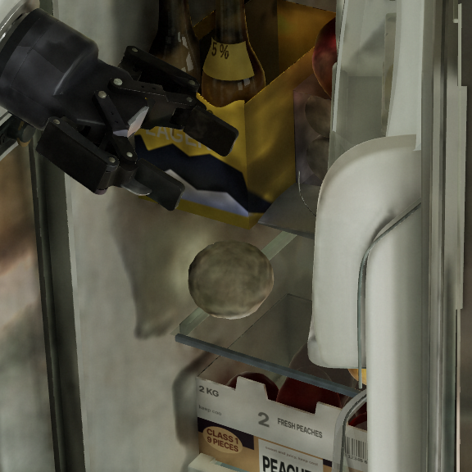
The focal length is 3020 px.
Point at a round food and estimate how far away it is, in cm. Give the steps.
Location: (242, 285)
Edges: (197, 253), (261, 304)
Span in the image = sqrt((261 - 197)^2 + (304 - 253)^2) = 82 px
True span ≈ 8.0 cm
Depth = focal length * true span / span in the image = 3020 * 8.0 / 82 = 294.6 cm
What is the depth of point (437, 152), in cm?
186.3
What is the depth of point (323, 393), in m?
3.005
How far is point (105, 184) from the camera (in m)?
2.062
